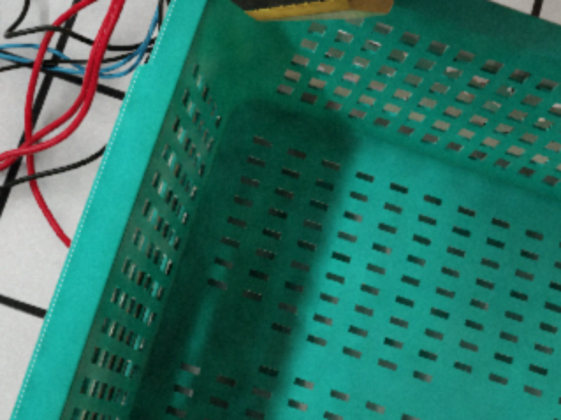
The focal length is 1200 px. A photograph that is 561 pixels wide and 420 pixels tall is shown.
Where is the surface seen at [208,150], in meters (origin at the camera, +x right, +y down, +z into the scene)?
(-0.030, -0.025, 0.492)

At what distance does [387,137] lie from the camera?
511 millimetres

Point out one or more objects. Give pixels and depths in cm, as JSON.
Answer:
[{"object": "black cable", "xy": [74, 36], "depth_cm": 48.1}, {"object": "green basket", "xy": [451, 417], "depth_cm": 50.8}]

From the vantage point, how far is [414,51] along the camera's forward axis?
0.444 meters

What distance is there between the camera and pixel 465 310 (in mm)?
514

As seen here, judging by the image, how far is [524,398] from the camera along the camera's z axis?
0.513 meters

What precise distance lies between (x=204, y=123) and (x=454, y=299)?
13.3 centimetres

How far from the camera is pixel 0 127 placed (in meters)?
0.506

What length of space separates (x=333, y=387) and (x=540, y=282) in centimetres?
10.0

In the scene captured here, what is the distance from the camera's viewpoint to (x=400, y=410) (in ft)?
1.656

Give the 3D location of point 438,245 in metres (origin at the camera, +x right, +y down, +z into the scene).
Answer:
(0.066, 0.014, 0.516)

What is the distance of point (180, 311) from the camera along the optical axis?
495mm

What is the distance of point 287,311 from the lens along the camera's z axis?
0.502 metres
